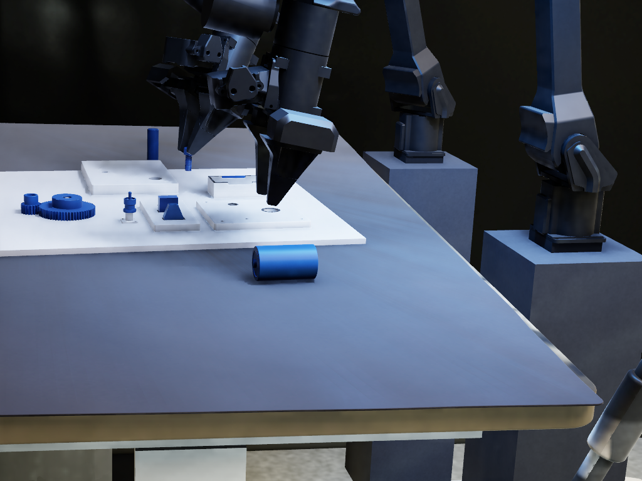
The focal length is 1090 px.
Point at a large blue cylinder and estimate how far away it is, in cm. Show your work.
Position in the image: (277, 269)
Opposite edges: (252, 263), (318, 261)
Size in pixels = sqrt((318 - 252)^2 + (263 - 261)^2) = 66 px
Real size: about 6.3 cm
Depth = focal length * real size / size in pixels = 1090 * 6.3 / 66 = 104.0 cm
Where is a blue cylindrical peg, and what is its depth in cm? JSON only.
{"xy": [151, 139], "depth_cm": 154.5}
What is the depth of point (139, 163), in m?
1.452
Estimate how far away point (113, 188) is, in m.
1.324
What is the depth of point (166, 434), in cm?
75.4
